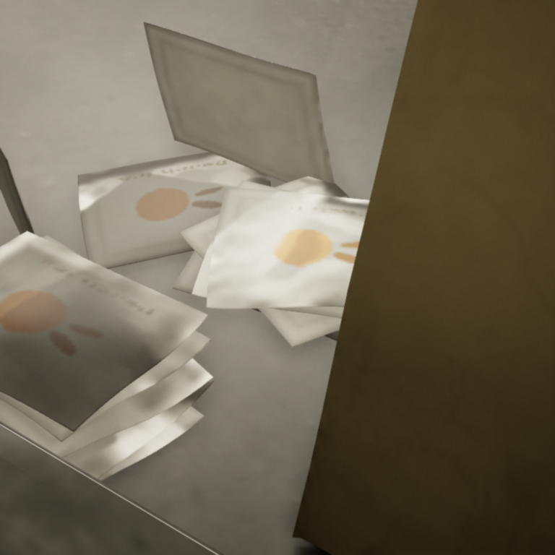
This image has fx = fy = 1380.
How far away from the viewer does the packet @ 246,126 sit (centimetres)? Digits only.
40.4
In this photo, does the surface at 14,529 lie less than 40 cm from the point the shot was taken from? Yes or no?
Yes
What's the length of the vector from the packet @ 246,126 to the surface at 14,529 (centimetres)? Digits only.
21.9
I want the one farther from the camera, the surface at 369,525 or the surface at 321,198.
surface at 321,198
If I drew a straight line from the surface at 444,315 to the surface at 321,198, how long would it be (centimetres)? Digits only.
13.3
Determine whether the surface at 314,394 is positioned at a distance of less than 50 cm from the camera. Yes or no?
Yes
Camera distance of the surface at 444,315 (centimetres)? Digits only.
26.4
